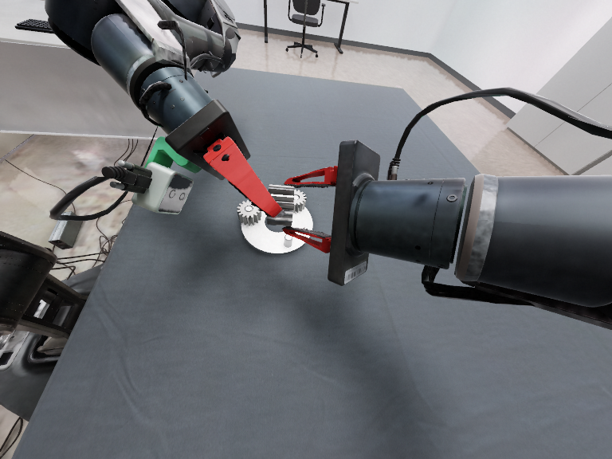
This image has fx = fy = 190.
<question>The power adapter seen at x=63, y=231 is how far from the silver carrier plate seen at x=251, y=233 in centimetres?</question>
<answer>152.6 centimeters.</answer>
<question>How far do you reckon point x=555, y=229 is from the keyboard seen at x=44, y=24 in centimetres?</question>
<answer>212.9 centimeters.</answer>
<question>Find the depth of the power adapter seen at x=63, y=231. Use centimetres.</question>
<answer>112.1 centimeters.</answer>
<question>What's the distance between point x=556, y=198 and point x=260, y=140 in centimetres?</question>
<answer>55.1 centimeters.</answer>
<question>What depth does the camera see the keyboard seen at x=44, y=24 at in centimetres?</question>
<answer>104.7 centimeters.</answer>
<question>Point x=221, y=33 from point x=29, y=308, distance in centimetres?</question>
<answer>77.4 centimeters.</answer>
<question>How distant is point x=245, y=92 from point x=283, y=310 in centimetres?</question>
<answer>73.5 centimeters.</answer>
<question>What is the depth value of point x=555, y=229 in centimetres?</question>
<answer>7.8 centimeters.</answer>
